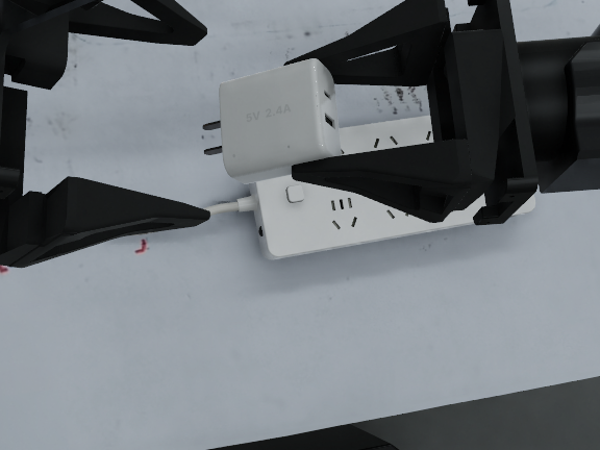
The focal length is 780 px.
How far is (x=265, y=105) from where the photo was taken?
1.174ft

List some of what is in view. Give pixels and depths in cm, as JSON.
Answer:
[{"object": "white usb wall charger", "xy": [292, 132], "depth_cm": 35.0}]

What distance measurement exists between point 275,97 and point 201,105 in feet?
0.775

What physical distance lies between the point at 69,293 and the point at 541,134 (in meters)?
0.345

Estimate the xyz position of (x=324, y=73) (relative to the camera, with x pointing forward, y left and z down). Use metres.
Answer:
(0.363, -0.011, -0.071)

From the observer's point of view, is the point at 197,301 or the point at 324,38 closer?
the point at 197,301

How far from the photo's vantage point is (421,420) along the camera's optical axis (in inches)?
48.76

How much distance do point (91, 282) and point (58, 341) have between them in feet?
0.151

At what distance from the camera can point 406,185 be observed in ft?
1.245

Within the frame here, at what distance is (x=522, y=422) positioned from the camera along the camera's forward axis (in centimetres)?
127.6

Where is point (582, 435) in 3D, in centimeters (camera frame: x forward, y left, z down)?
(129.8, -46.5, 34.7)

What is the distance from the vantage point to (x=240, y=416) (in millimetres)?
563

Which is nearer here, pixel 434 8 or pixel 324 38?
pixel 434 8

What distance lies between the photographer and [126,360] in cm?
54.9

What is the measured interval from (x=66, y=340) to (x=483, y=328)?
31.6 cm

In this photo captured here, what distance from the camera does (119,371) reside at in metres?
0.547

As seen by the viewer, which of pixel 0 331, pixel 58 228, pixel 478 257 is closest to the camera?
pixel 58 228

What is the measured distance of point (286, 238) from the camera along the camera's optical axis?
22.00 inches
